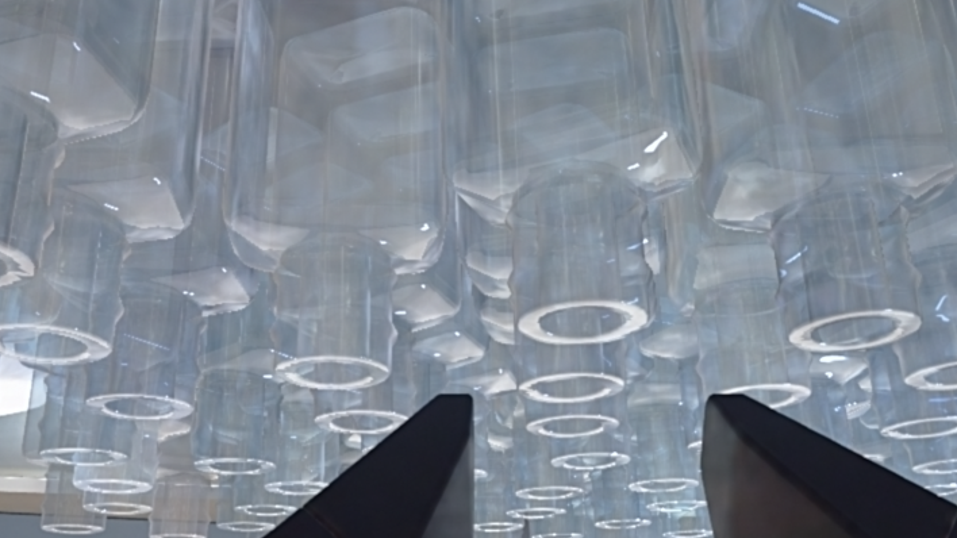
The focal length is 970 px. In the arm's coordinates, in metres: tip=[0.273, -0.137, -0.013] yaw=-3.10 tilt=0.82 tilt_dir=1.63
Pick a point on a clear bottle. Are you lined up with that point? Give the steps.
Clear bottle: pixel (581, 91)
Going straight down, the gripper lands at: (568, 137)
Error right in the image ≈ 0.002 m
Error up in the image ≈ 0.002 m
Image right, in the arm's axes = (cos(yaw), sin(yaw)) = (cos(-3.10), sin(-3.10)) = (-0.999, -0.042)
Image up, in the arm's axes = (-sin(yaw), cos(yaw)) = (0.042, -0.999)
Move = error right × image right + error up × image up = 0.002 × (-0.999, -0.042) + 0.002 × (0.042, -0.999) = (-0.002, -0.002) m
Goal = tip + move = (0.273, -0.137) + (-0.002, -0.002) = (0.271, -0.139) m
Distance to move = √((-0.002)² + (-0.002)²) = 0.003 m
Lined up (within 0.02 m)? 0.003 < 0.02, so yes
